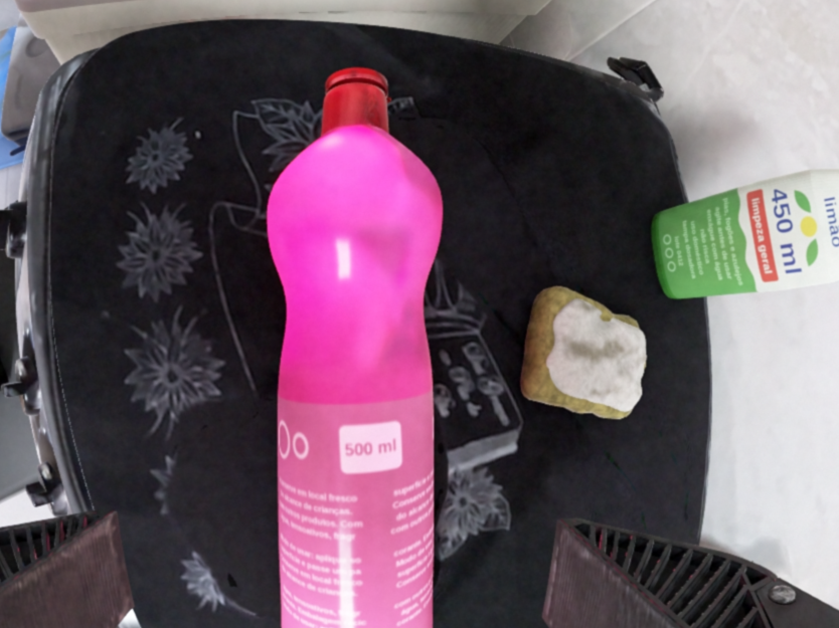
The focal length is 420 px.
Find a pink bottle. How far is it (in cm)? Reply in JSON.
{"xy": [353, 569], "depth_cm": 12.8}
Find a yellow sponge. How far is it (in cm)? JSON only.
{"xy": [568, 373], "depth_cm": 20.1}
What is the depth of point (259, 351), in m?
0.18
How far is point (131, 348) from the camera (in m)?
0.17
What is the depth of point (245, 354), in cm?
18.3
